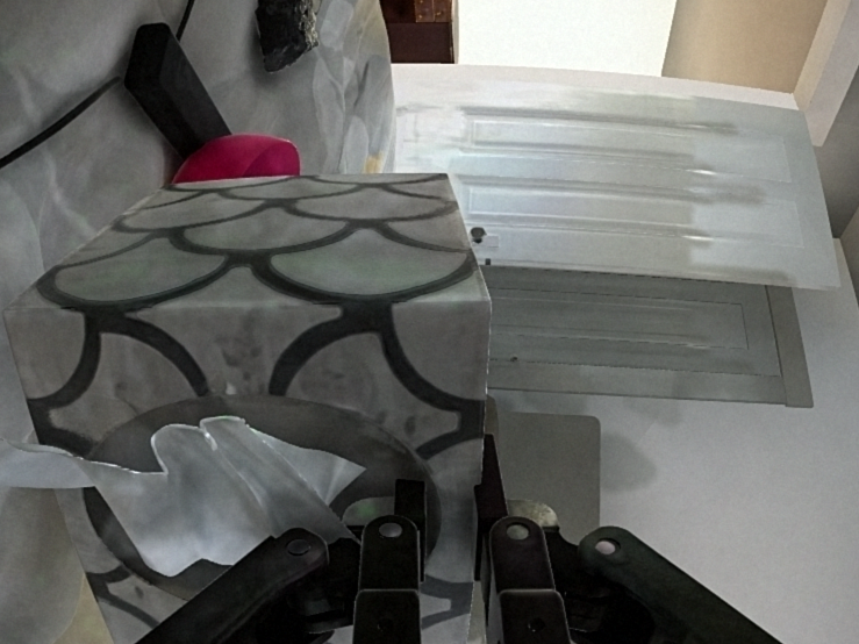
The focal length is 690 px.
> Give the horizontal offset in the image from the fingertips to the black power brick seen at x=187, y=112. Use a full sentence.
I need to move sideways to line up with the black power brick seen at x=187, y=112, and the move is 0.150 meters to the left.
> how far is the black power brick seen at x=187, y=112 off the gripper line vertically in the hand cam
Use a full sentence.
The tool-frame vertical offset from the gripper line to the black power brick seen at x=187, y=112 comes out to 0.068 meters up.
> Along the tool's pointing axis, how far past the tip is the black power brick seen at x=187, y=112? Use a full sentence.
Depth-wise, along the approach, the black power brick seen at x=187, y=112 lies in front of the fingers by 0.268 meters.
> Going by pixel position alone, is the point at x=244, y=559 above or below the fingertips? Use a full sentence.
The point at x=244, y=559 appears below the fingertips in the camera image.
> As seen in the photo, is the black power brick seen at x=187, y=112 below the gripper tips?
No.
